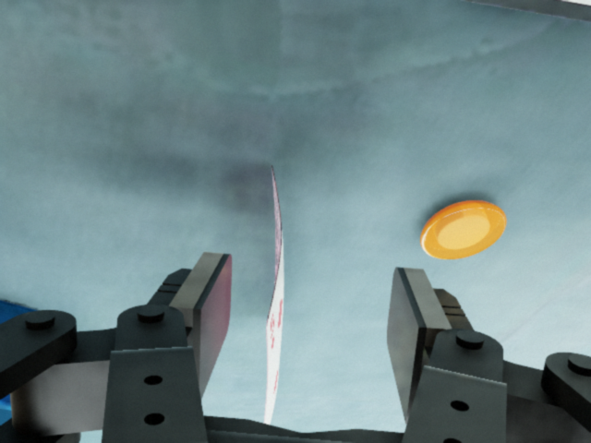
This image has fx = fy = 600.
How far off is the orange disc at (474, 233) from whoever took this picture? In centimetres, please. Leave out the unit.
20.6
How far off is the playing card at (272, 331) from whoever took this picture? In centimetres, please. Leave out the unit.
15.5
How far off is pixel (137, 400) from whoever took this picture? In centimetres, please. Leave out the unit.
7.8
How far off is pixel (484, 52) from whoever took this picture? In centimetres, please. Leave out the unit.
15.7
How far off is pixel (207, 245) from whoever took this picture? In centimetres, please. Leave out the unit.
20.5
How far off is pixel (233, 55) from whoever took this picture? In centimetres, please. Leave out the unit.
14.8
